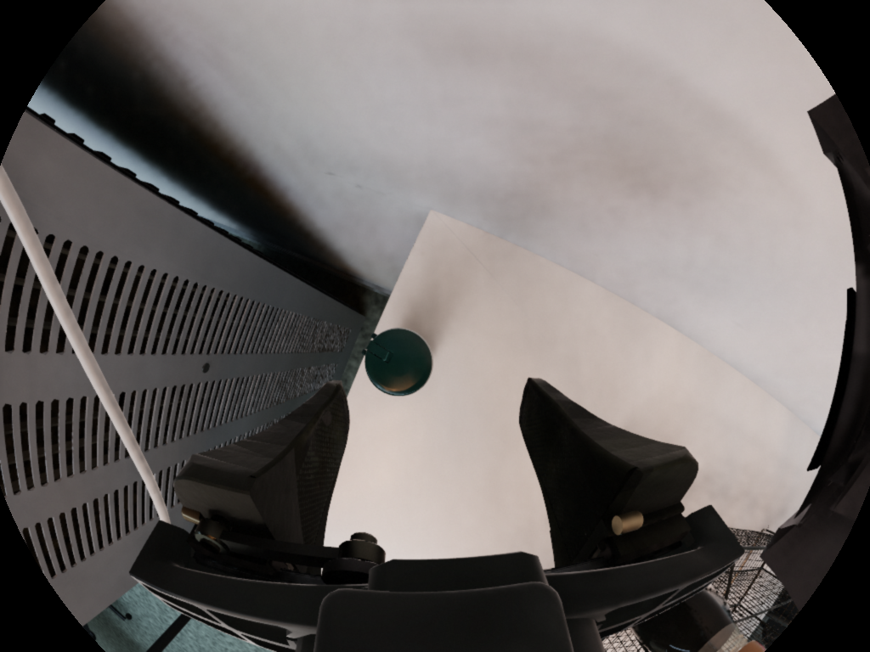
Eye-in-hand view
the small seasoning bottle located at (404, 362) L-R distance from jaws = left: 0.6 inches
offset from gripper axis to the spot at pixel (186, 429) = left: 10.9 inches; down: 5.3 inches
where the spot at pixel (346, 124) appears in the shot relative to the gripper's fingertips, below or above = above
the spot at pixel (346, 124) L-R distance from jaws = left: 2.2 inches
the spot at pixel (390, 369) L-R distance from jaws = left: 0.9 inches
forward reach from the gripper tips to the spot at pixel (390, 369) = 1.6 inches
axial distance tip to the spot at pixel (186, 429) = 4.5 inches
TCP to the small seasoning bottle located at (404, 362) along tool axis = 1.7 inches
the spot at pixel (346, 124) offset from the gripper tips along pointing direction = 4.6 inches
